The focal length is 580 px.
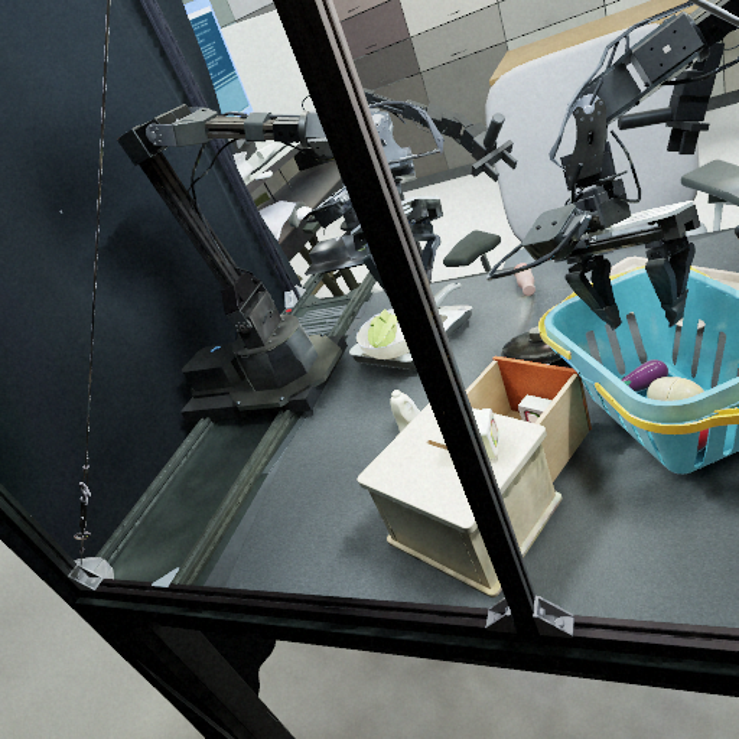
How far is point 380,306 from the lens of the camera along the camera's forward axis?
3.905ft

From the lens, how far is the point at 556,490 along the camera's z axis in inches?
25.48

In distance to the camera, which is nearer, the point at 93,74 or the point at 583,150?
the point at 583,150

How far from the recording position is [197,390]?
42.26 inches

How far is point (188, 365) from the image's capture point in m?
1.070

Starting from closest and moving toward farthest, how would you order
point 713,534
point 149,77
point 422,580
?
1. point 713,534
2. point 422,580
3. point 149,77

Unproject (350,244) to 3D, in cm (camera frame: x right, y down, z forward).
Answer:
(-4.7, -29.8, 137.8)

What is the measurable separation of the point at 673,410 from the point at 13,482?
762 mm

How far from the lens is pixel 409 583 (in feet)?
2.022

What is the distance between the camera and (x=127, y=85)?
0.967 m

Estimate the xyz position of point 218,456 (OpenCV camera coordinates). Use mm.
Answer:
(-249, 144, 953)

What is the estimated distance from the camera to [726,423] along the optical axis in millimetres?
506

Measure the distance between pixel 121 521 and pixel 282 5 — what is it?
82.9cm

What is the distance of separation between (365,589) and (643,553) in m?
0.284

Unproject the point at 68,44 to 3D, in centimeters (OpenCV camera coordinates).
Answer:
(-46.2, -50.0, 88.7)

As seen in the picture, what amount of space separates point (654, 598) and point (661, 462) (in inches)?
6.17

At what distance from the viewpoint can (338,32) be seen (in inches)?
10.65

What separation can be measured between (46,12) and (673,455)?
1.040 m

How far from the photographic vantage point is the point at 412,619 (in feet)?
1.834

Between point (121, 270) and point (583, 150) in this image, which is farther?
point (121, 270)

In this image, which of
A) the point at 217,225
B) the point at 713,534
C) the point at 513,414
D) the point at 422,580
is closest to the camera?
the point at 713,534

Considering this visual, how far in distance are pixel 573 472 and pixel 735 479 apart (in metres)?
0.156

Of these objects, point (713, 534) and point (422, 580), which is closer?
point (713, 534)
